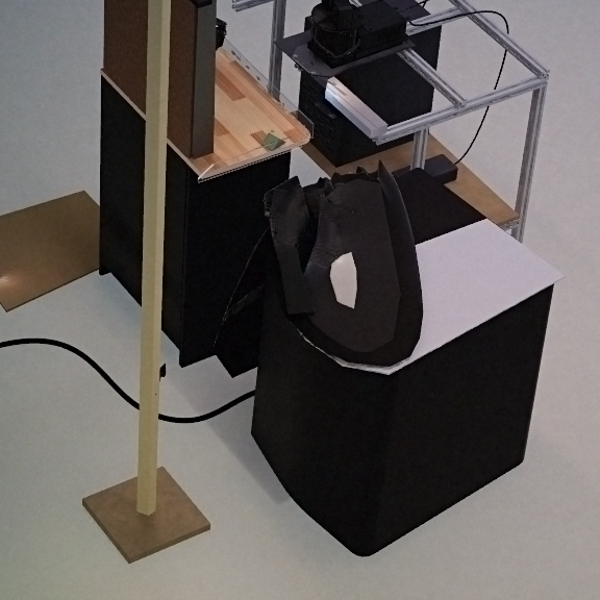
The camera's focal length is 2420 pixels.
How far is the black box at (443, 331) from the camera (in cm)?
483.3
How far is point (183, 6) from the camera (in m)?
4.424
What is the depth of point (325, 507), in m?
4.621
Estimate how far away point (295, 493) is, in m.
4.689
